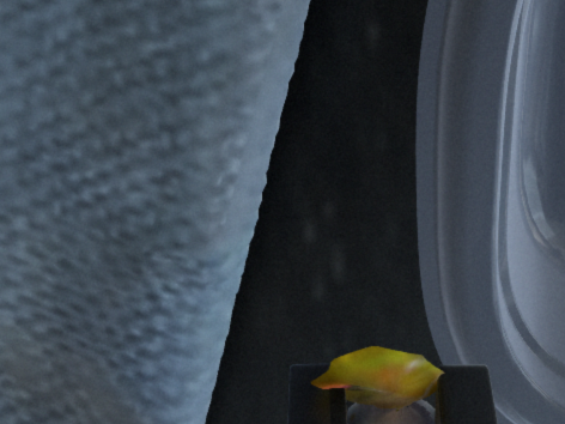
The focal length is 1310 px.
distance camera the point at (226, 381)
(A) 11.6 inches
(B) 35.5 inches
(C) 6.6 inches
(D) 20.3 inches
(A)
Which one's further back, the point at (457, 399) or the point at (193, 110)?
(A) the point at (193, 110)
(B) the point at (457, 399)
(A)
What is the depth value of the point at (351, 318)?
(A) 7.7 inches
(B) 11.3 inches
(B)
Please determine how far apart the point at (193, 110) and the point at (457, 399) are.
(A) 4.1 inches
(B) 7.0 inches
(A)
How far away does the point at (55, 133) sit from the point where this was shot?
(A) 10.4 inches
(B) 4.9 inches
(A)
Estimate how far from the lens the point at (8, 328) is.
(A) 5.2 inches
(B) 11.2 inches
(B)
